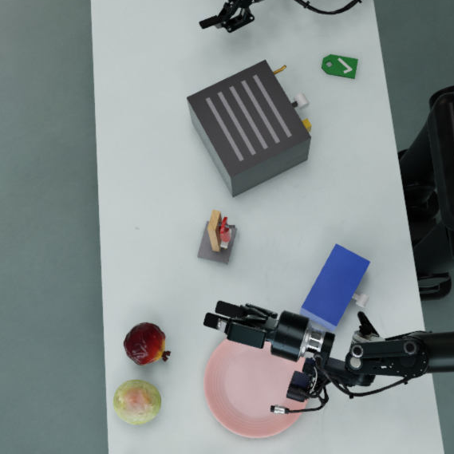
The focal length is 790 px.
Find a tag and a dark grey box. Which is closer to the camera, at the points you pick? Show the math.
Tag: at (343, 65), depth ~ 164.5 cm
Dark grey box: at (246, 113), depth ~ 148.1 cm
Comparison: 148.1 < 164.5
Closer: dark grey box
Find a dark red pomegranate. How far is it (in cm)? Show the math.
Location: (145, 340)
Edges: (125, 350), (165, 338)
Apparent size = sqrt((165 - 125)**2 + (350 - 338)**2) = 42 px
Real size ~ 7.5 cm
Depth = focal length * real size / apparent size = 790 * 7.5 / 42 = 141.1 cm
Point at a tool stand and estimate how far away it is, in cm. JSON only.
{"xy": [208, 241], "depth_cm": 152.5}
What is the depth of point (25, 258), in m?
2.27
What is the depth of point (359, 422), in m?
1.44
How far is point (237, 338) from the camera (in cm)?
123.8
